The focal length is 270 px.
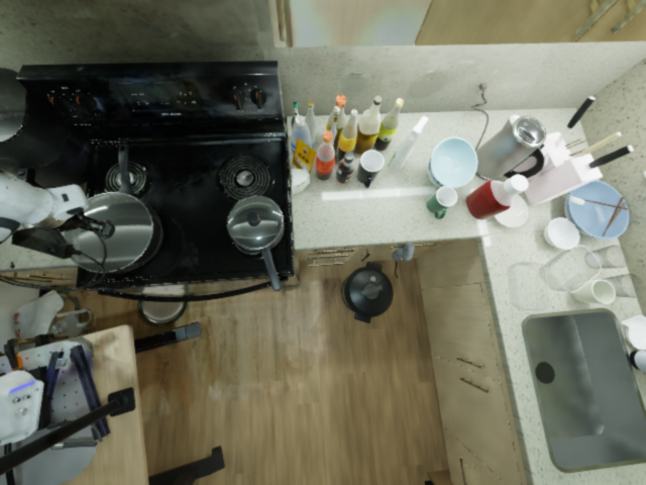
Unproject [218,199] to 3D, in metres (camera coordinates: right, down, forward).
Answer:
(-0.404, -0.166, 1.040)

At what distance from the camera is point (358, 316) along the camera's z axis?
1.603 meters

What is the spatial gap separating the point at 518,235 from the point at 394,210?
0.533 m

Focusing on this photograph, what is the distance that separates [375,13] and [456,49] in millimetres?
604

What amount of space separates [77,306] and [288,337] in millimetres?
1380

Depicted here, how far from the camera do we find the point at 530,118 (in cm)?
96.7

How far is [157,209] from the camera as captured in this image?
101.8 centimetres

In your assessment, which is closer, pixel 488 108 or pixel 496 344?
pixel 496 344

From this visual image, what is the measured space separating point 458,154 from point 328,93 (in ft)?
1.911

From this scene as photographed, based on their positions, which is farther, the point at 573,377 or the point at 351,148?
the point at 573,377

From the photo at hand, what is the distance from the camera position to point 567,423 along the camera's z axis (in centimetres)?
114.7

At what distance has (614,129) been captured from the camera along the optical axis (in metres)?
1.137

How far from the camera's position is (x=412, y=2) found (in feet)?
1.597

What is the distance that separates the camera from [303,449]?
1.668 metres

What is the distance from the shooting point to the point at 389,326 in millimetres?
1855

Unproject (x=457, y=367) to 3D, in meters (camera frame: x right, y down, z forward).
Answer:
(0.712, 0.659, 1.420)

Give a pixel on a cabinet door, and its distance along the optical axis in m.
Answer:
(462,326), 1.347 m

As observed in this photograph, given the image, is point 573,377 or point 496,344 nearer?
point 496,344
